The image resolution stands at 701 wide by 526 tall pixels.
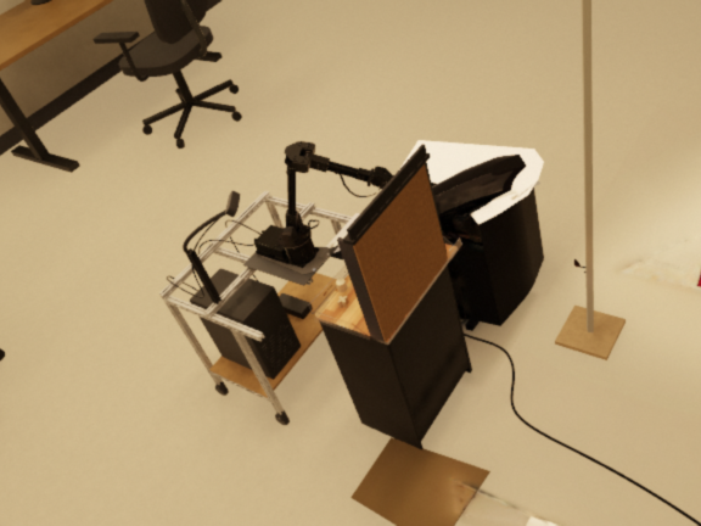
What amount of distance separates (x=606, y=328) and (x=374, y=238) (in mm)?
1086

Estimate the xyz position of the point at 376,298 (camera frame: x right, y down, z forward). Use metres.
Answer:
(0.066, 0.090, 1.726)

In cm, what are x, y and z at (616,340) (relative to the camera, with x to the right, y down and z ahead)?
(89.2, 25.9, 227.7)

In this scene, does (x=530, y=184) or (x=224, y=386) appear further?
(x=224, y=386)

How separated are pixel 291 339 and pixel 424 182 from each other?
82.3cm

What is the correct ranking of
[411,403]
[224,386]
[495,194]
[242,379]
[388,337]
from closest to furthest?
[388,337]
[411,403]
[495,194]
[242,379]
[224,386]

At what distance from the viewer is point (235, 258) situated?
2.27 m

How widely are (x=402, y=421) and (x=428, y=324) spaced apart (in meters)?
0.34

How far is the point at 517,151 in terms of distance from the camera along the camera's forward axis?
2.36 metres

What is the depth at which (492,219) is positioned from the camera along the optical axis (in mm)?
2194

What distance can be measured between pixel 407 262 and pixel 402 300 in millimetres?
106

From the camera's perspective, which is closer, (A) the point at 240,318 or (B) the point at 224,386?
(A) the point at 240,318

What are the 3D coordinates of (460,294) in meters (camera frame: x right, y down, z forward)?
(0.392, 0.110, 2.430)

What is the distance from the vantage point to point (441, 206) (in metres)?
2.18

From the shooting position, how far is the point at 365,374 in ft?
6.63

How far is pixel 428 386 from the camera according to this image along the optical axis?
82.52 inches

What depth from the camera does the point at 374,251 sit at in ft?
5.46

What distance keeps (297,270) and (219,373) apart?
56.5 cm

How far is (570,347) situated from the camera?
2301mm

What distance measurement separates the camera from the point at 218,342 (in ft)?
7.75

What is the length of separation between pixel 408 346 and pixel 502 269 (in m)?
0.58

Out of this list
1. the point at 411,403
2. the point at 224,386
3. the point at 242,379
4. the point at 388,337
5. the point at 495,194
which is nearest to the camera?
the point at 388,337

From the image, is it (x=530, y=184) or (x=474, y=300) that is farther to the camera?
(x=474, y=300)
